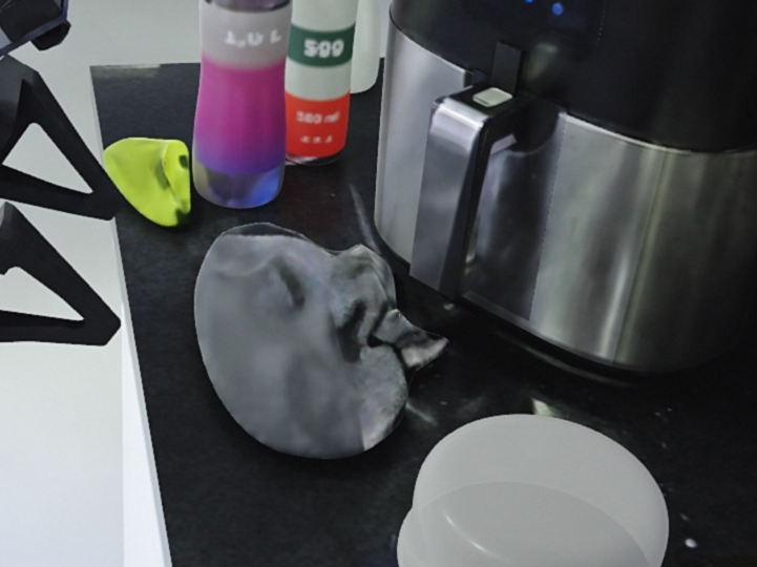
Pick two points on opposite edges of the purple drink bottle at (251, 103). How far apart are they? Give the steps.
True span: about 6.8 cm
Edges: (197, 101), (285, 105)
Apparent span = sqrt((285 - 197)^2 + (105 - 101)^2) = 88 px
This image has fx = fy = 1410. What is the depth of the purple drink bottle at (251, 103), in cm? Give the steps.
Distance = focal length * true span / apparent span = 1410 * 6.8 / 88 = 109.0 cm
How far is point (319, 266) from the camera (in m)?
1.01
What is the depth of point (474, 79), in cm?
90.6
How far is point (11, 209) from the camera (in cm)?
56.1
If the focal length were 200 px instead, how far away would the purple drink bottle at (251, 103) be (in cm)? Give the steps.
Distance = focal length * true span / apparent span = 200 * 6.8 / 88 = 15.5 cm
